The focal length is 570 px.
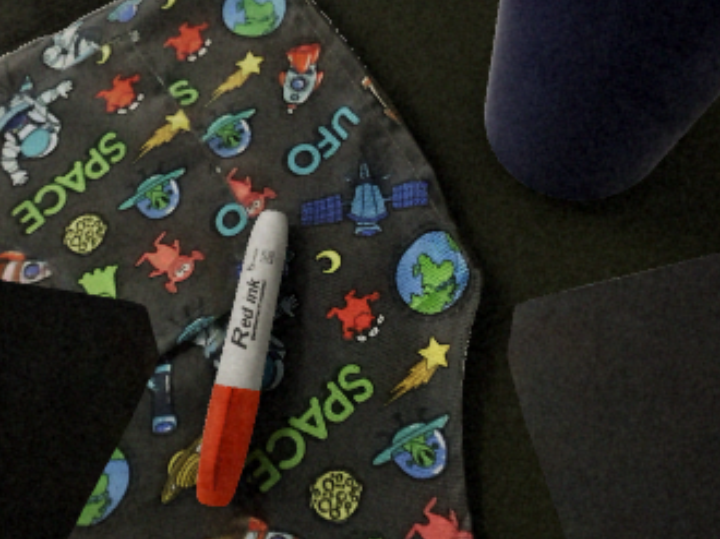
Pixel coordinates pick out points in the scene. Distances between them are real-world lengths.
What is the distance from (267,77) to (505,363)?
7.82 inches

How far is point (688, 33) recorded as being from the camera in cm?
14.6

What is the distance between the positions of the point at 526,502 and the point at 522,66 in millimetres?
183

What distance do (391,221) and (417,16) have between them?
0.401 feet

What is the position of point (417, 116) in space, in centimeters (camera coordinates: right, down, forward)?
(3.2, -8.2, 30.1)

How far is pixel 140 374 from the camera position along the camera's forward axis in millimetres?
93

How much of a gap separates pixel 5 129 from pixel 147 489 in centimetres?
21.9

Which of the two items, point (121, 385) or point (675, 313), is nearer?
point (675, 313)

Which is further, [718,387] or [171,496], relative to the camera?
[171,496]

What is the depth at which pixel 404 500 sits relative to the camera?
258mm

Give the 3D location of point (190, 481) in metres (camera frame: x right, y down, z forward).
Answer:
(-0.078, 0.098, 0.275)

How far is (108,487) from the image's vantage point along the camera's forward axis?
276mm

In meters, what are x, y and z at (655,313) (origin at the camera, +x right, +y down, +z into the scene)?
(0.026, 0.004, 0.049)

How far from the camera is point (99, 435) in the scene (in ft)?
0.264

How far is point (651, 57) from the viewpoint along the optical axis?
15.8 cm

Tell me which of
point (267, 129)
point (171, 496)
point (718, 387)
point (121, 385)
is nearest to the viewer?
point (718, 387)

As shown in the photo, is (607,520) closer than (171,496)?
Yes

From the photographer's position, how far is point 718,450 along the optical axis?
0.135 ft

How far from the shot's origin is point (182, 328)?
0.286 meters

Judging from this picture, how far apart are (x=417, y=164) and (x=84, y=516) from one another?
22.9cm

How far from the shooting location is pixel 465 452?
0.858 ft

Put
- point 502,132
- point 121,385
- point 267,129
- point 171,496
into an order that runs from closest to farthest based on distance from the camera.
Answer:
1. point 121,385
2. point 502,132
3. point 171,496
4. point 267,129

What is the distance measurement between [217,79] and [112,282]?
0.125 metres
